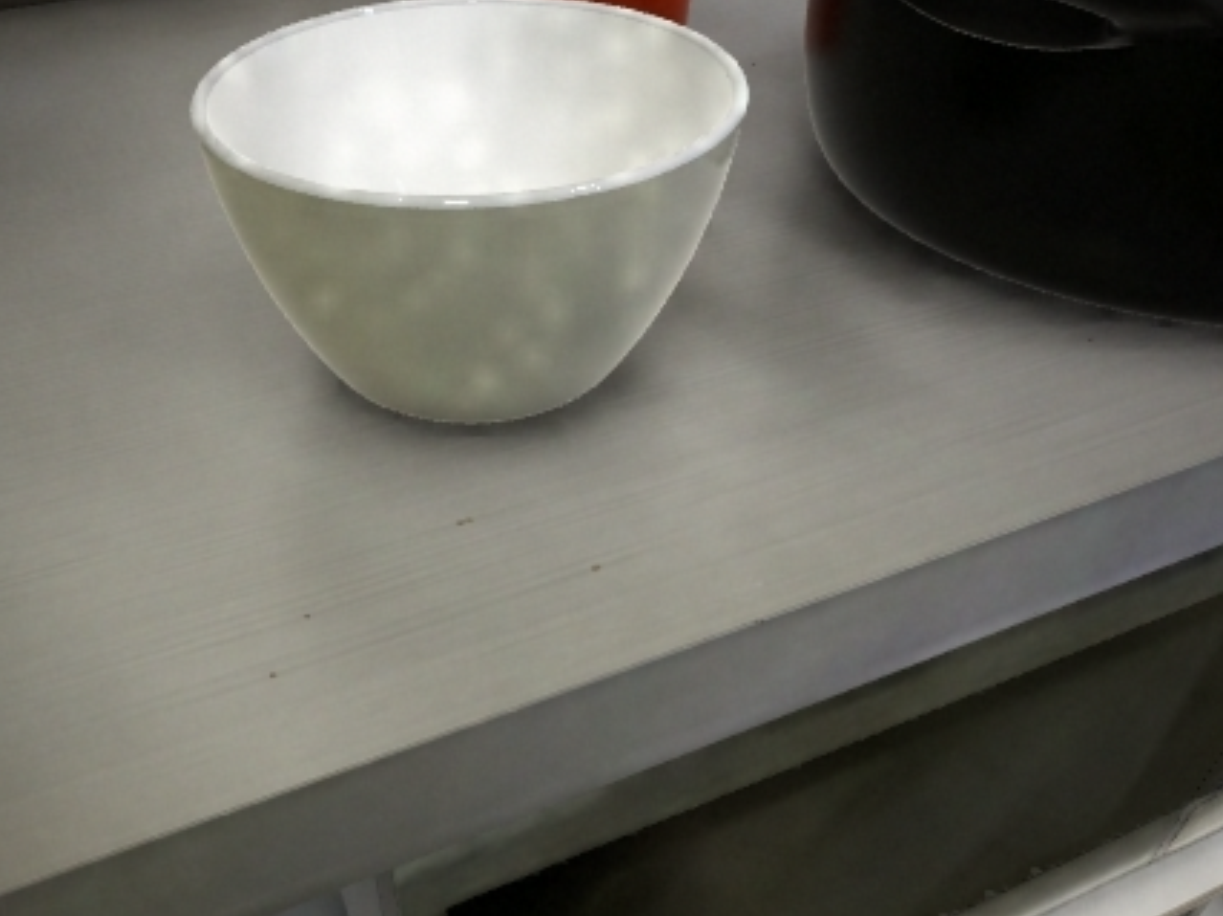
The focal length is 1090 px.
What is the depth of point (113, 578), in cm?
24.3
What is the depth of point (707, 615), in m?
0.228
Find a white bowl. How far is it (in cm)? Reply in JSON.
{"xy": [409, 228], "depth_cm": 21.6}
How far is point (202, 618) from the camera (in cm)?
23.3
